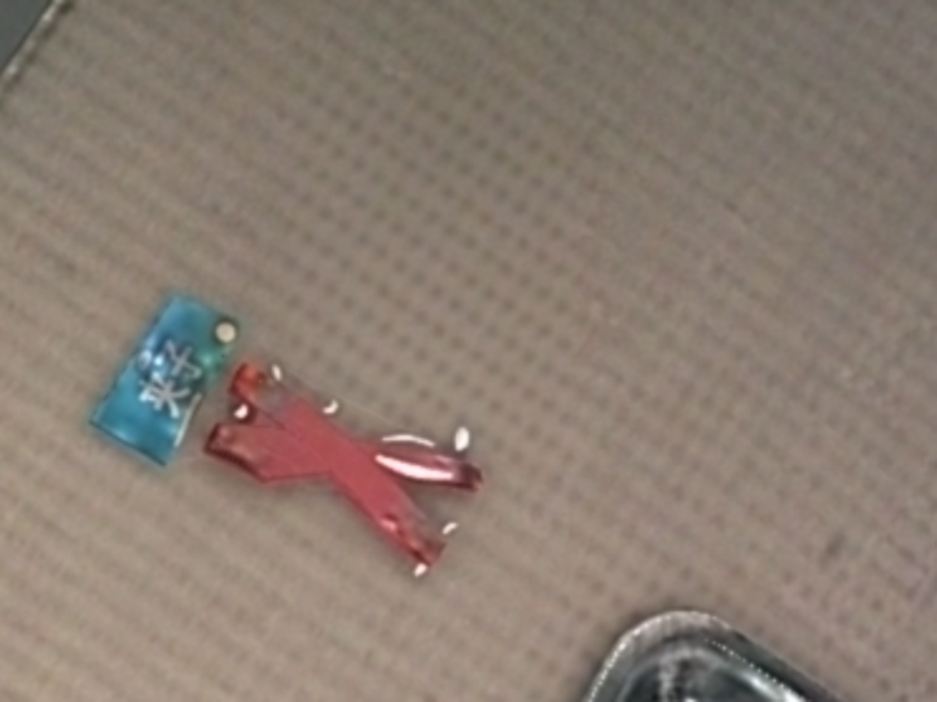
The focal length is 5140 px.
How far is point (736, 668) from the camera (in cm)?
175.2
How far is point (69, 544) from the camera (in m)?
1.723
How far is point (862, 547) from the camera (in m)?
1.790
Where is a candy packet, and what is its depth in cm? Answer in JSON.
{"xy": [205, 383], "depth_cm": 174.0}
